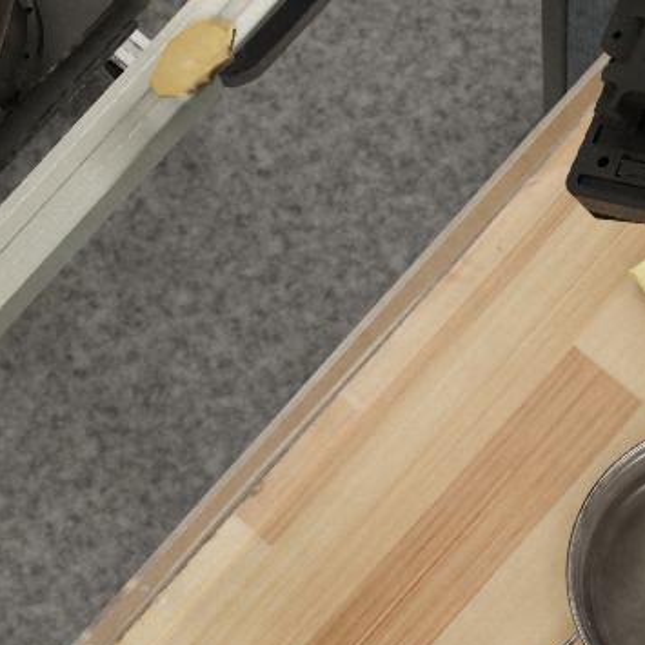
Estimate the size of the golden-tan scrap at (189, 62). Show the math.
True size ≈ 3.5 cm
Edges: (151, 87), (235, 33)
Apparent size = √((235 − 151)² + (87 − 33)²) = 100 px
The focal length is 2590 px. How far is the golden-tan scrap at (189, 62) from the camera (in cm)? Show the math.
Depth = focal length × true size / apparent size = 2590 × 3.5 / 100 = 90.7 cm
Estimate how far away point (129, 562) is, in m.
1.478
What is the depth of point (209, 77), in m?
0.893
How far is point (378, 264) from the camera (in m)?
1.509
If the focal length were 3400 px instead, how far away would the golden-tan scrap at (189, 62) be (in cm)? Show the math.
Depth = focal length × true size / apparent size = 3400 × 3.5 / 100 = 119.0 cm
